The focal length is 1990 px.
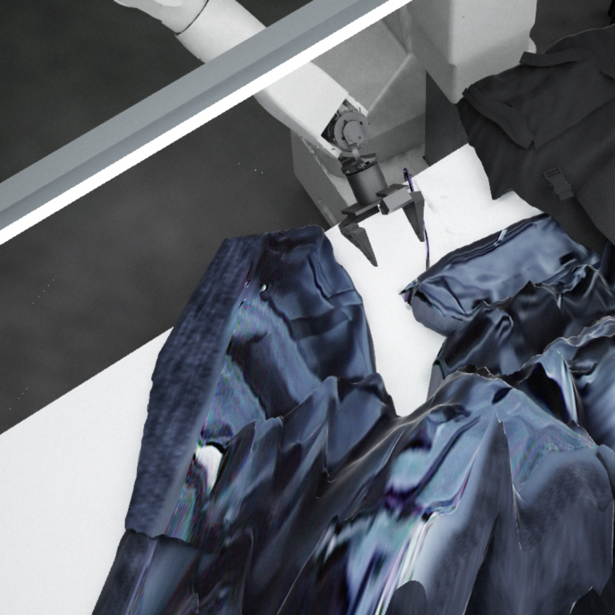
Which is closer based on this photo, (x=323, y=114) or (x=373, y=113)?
(x=323, y=114)

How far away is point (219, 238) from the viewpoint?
13.976 feet

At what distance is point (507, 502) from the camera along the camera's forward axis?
106.21 inches

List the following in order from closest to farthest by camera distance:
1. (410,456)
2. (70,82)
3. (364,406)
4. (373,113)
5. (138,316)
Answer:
1. (410,456)
2. (364,406)
3. (373,113)
4. (138,316)
5. (70,82)

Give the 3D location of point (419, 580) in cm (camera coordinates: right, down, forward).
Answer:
(15.3, 37.4, 271.6)

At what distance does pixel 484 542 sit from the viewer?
2.684 m

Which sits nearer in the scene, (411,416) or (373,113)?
(411,416)

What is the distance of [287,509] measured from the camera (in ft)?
9.905

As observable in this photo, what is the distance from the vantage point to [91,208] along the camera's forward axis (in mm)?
4313

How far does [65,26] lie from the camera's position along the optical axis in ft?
15.010

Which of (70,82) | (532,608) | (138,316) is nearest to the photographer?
(532,608)

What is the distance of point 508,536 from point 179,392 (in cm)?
71.7

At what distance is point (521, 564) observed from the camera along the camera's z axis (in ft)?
8.702

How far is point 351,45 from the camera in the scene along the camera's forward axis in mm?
3955

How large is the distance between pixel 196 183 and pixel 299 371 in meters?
1.240

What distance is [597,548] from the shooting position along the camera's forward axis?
2637 mm

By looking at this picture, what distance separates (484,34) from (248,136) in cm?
97.0

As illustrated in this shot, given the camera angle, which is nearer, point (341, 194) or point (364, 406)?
point (364, 406)

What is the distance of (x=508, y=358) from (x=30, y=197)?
129.5cm

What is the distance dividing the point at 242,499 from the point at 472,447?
0.402m

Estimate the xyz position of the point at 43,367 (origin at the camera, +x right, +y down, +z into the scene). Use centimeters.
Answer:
(-54.6, 12.3, 411.4)

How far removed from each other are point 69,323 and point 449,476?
152.3 centimetres

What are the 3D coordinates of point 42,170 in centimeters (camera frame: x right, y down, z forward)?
(-27.3, -14.1, 204.9)
